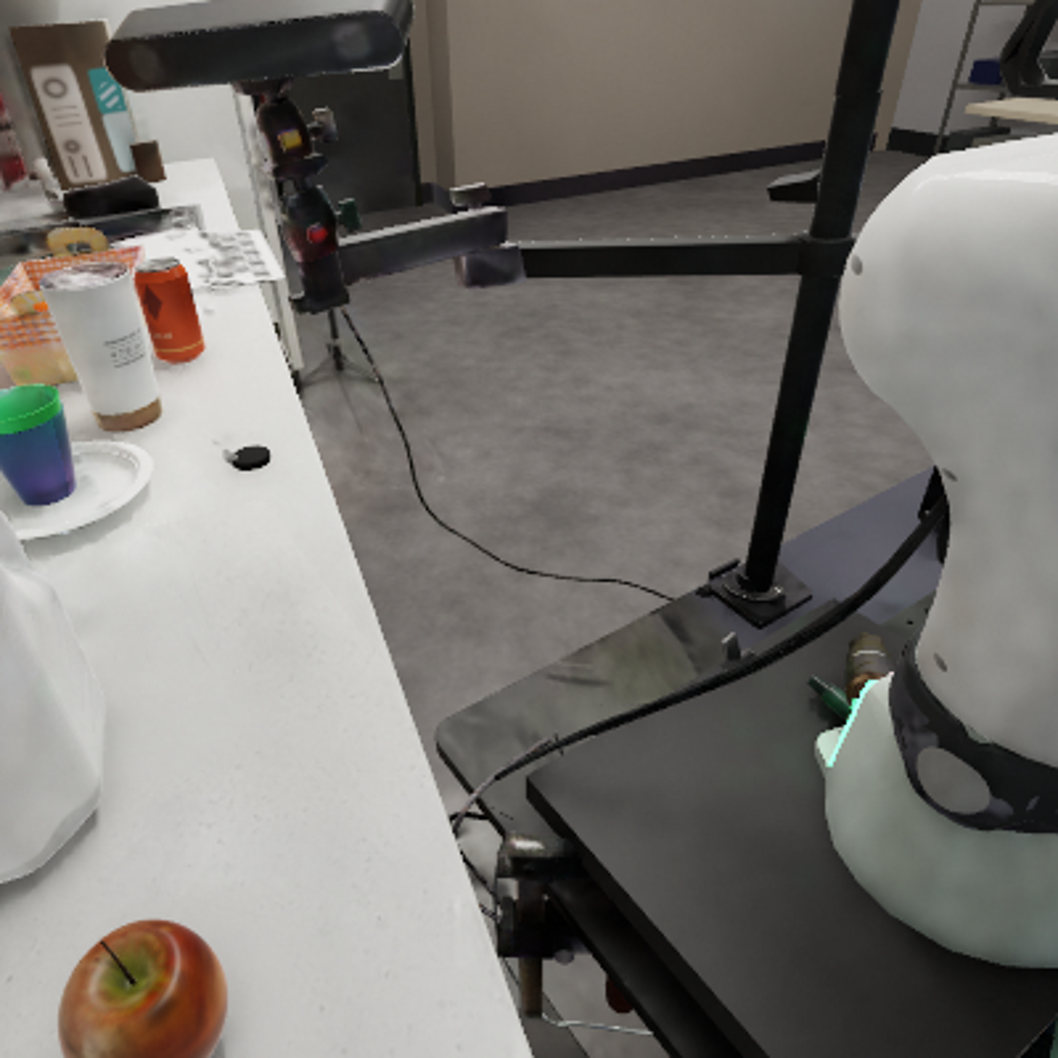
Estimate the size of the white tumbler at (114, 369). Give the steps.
Actual size: about 17.8 cm
Endpoints: (79, 264), (134, 429)
Size in the image = sqrt((134 - 79)^2 + (429 - 264)^2) = 174 px
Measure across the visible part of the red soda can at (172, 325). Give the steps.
Actual size: about 12.8 cm
Endpoints: (156, 259), (182, 363)
Size in the image = sqrt((182 - 156)^2 + (363 - 259)^2) = 107 px
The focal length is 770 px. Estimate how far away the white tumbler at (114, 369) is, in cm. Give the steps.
Depth = focal length * actual size / size in the image = 770 * 17.8 / 174 = 78.8 cm
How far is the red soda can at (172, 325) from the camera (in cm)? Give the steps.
Depth = focal length * actual size / size in the image = 770 * 12.8 / 107 = 92.1 cm
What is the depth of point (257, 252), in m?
1.422
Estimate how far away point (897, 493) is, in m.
0.859
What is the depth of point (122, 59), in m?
0.424
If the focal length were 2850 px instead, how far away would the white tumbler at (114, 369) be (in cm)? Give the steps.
Depth = focal length * actual size / size in the image = 2850 * 17.8 / 174 = 291.6 cm
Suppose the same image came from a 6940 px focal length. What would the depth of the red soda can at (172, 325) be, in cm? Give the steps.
Depth = focal length * actual size / size in the image = 6940 * 12.8 / 107 = 830.2 cm
